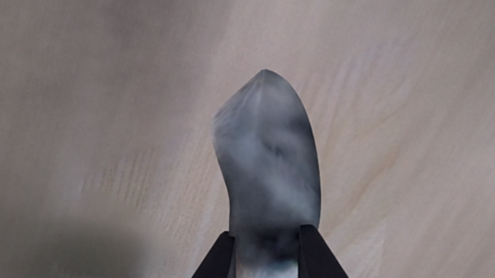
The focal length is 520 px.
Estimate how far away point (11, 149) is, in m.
0.169
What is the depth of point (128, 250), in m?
0.197
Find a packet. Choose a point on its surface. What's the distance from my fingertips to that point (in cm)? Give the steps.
Where the fingertips would meet: pixel (267, 249), depth ≈ 11.3 cm
Packet: pixel (268, 232), depth ≈ 10.7 cm
Ahead = object depth − fingertip depth = 10.7 − 11.3 = -0.6 cm
Right of the fingertips ≈ 0.0 cm
Down from the fingertips ≈ -0.5 cm
Straight-line distance = √(ahead² + right² + down²) = √((-0.6)² + 0.0² + (-0.5)²) = 0.8 cm
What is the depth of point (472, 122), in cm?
19.3
